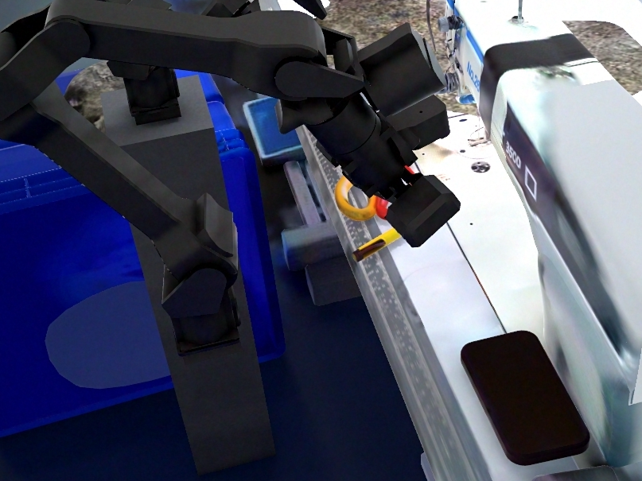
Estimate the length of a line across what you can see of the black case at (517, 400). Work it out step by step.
Actual span ~ 8.5 cm
Endpoints: (486, 416), (561, 380)
Span in pixels = sqrt((561 - 486)**2 + (416 - 380)**2) = 83 px
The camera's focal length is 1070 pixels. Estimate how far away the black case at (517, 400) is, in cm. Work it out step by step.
Depth = focal length * actual span / span in pixels = 1070 * 8.5 / 83 = 109.6 cm
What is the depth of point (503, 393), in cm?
104.0
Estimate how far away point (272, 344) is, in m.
2.077
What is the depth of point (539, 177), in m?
1.012
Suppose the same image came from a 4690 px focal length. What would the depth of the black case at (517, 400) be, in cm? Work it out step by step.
Depth = focal length * actual span / span in pixels = 4690 * 8.5 / 83 = 480.3 cm
